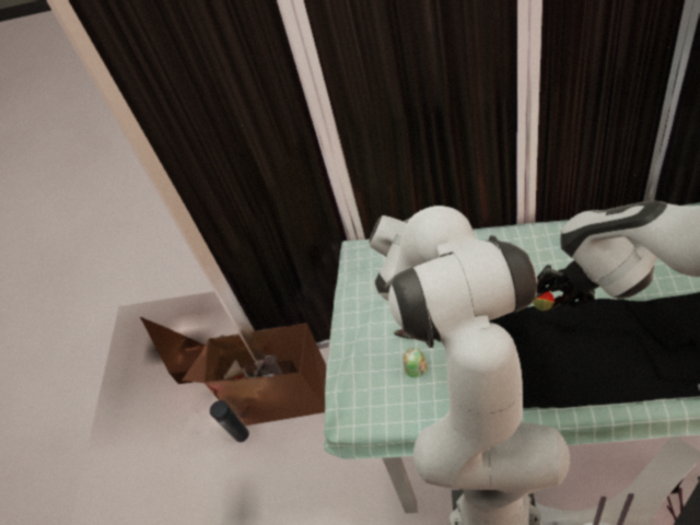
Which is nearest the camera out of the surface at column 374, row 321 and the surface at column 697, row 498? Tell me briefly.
The surface at column 697, row 498 is in front.
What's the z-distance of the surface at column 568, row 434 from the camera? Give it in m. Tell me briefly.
1.47 metres from the camera.
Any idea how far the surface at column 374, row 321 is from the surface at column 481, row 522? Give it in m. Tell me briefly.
approx 0.62 metres
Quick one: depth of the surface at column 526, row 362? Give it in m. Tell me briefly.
About 1.56 metres from the camera.
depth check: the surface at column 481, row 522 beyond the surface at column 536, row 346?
No.
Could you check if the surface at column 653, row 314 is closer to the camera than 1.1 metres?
No.
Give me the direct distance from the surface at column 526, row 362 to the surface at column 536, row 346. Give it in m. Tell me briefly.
It comes to 0.05 metres.
